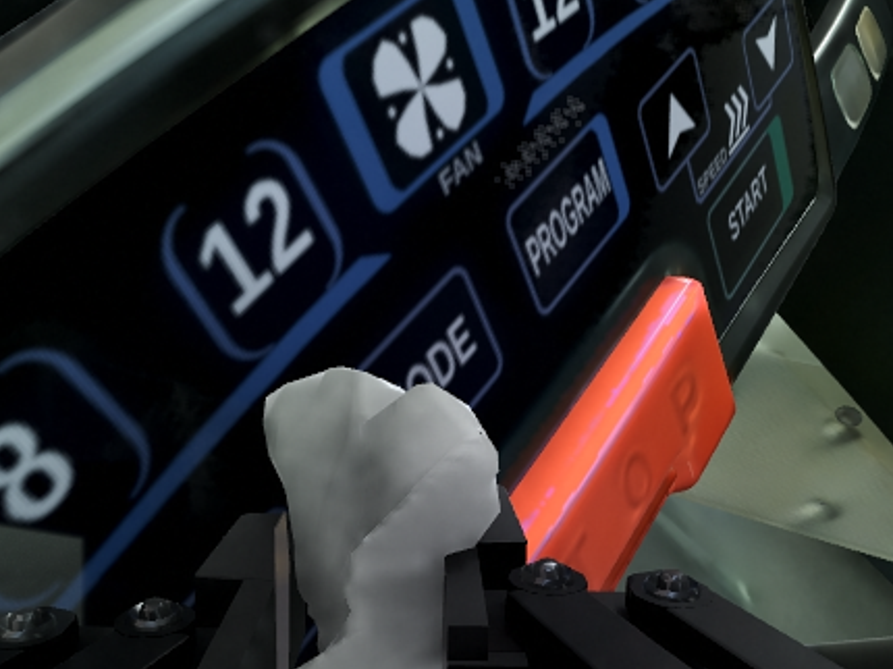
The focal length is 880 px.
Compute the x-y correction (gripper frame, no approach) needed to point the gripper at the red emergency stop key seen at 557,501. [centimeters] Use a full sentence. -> In the gripper frame, pointing the fingers straight at the red emergency stop key seen at 557,501 calls for a shift of 3.0 cm to the right and 1.2 cm down.
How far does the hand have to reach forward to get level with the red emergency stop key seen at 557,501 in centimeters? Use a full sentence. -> In the pointing direction, the distance still to close between the jaws and the red emergency stop key seen at 557,501 is 5.7 cm.
